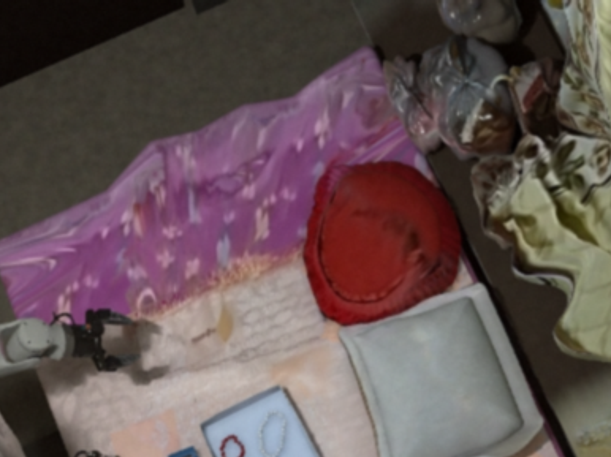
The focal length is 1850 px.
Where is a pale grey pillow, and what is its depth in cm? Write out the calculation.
Location: (436, 396)
Edge pixels: (367, 415), (518, 363)
Span in pixels = sqrt((518 - 367)^2 + (415 - 363)^2) = 160 px
Real span: about 37.0 cm
Distance = focal length * real span / span in pixels = 1850 * 37.0 / 160 = 427.8 cm
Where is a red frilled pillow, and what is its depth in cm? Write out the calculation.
Location: (382, 242)
Edge pixels: (302, 257), (455, 218)
Span in pixels = sqrt((455 - 302)^2 + (257 - 218)^2) = 158 px
Real span: about 37.9 cm
Distance = focal length * real span / span in pixels = 1850 * 37.9 / 158 = 443.8 cm
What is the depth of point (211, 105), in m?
5.225
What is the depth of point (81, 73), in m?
5.306
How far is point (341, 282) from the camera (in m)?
4.361
